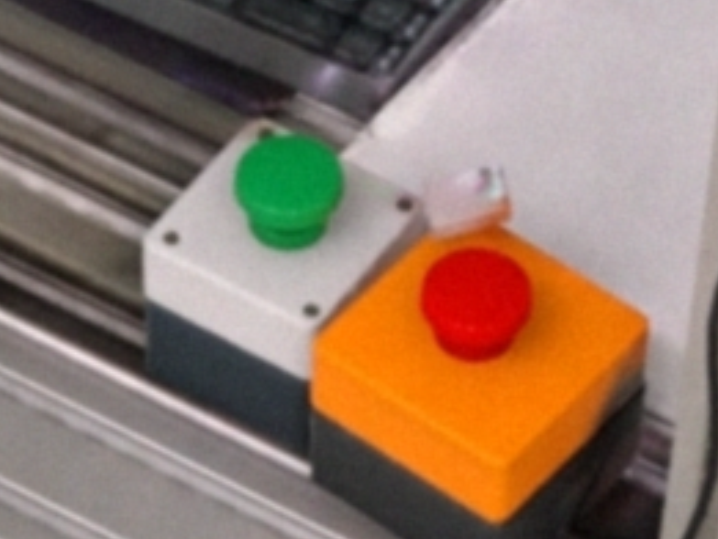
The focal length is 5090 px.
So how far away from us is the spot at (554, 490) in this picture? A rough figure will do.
Roughly 169 cm.
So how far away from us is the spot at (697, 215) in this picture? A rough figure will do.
Roughly 181 cm.
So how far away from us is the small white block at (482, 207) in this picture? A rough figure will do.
Roughly 171 cm.
